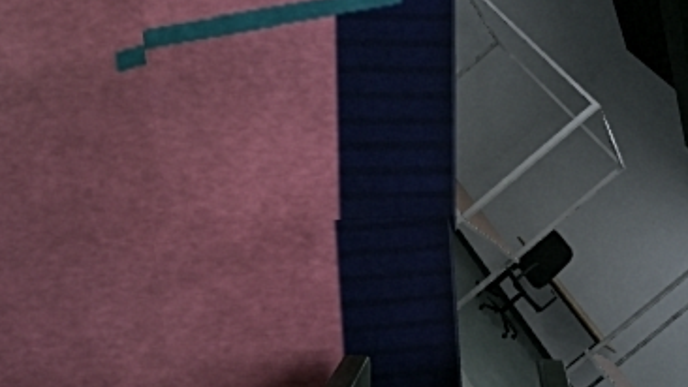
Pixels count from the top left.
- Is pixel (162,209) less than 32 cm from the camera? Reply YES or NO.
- YES.
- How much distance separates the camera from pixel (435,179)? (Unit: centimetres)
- Roughly 16.3 cm.
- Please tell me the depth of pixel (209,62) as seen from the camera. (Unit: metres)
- That's 0.166 m.
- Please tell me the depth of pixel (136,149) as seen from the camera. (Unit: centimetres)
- Pixel (136,149) sits about 17.2 cm away.
